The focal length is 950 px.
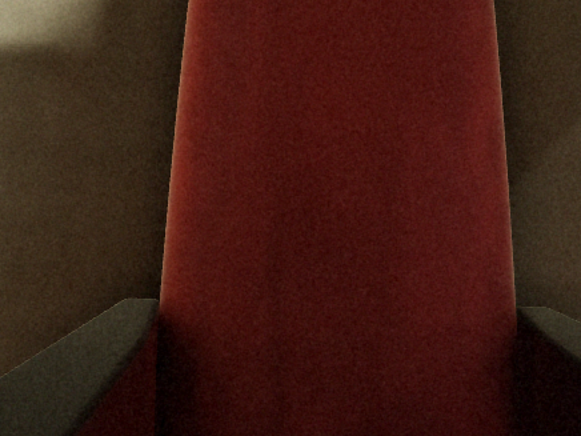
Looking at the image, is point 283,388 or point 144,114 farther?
point 144,114

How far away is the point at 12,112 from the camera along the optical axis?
0.423 ft

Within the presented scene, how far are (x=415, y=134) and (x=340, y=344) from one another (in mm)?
23

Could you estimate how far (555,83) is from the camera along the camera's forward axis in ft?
0.44

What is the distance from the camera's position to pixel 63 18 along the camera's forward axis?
130 millimetres

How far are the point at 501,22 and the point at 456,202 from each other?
4.3cm

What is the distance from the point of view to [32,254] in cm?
12.8

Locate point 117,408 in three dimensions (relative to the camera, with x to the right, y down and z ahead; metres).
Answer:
(-0.015, 0.017, 0.083)

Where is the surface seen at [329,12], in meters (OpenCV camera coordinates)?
(0.004, -0.021, 0.099)

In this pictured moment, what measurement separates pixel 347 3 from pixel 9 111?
54 millimetres

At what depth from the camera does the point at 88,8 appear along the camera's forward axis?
0.427 feet

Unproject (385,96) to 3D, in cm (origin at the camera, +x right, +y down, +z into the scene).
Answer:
(1.0, -1.3, 9.9)

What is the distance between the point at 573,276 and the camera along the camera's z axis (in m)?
0.13

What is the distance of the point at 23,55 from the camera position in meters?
0.13

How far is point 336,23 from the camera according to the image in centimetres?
9.9

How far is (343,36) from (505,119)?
0.04 meters

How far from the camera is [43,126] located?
0.13 metres

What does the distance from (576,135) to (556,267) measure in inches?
0.72

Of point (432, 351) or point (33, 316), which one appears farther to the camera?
point (33, 316)

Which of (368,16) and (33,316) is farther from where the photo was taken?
(33,316)
